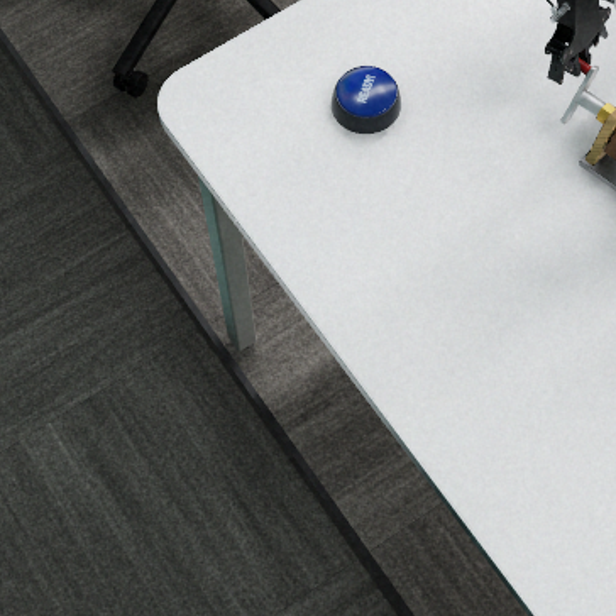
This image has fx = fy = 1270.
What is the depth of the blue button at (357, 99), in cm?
156.9
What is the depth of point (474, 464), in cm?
139.6
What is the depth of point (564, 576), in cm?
133.7
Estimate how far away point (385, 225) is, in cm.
153.0
